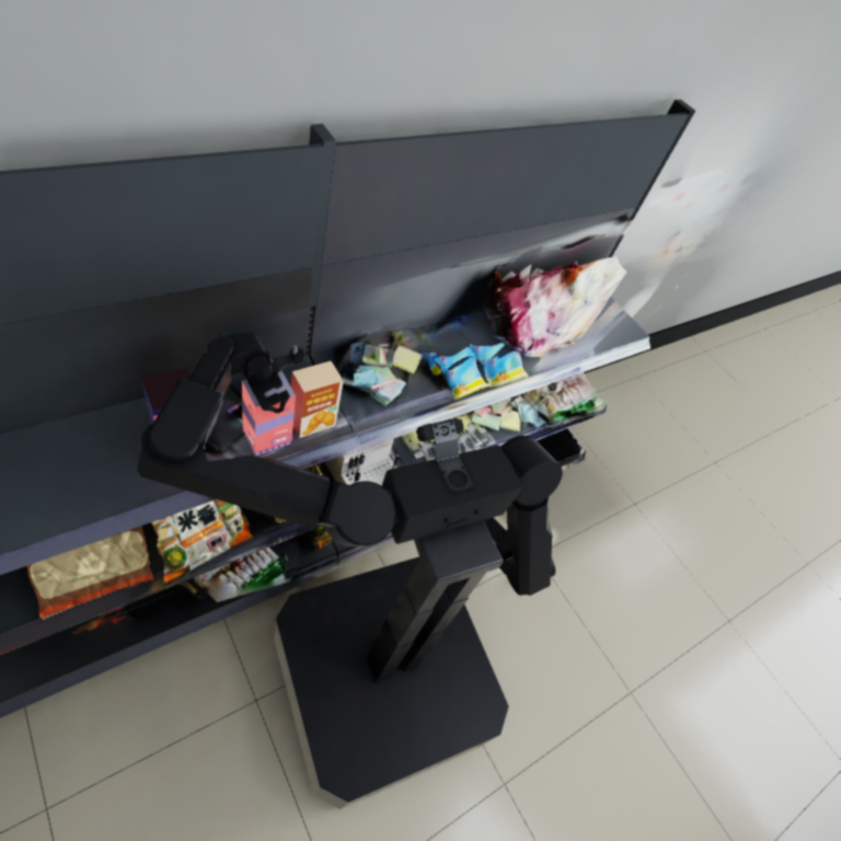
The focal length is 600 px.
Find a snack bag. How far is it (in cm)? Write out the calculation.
Location: (522, 322)
Endpoints: (520, 271), (538, 356)
Apparent size = √((538 − 520)² + (356 − 271)²) = 87 px
Actual size ≈ 28.2 cm
Depth = focal length × actual size / apparent size = 600 × 28.2 / 87 = 194.5 cm
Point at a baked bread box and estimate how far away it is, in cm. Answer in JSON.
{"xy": [322, 415], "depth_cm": 155.9}
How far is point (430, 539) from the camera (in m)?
1.243
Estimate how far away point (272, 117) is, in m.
1.254
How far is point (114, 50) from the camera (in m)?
1.022
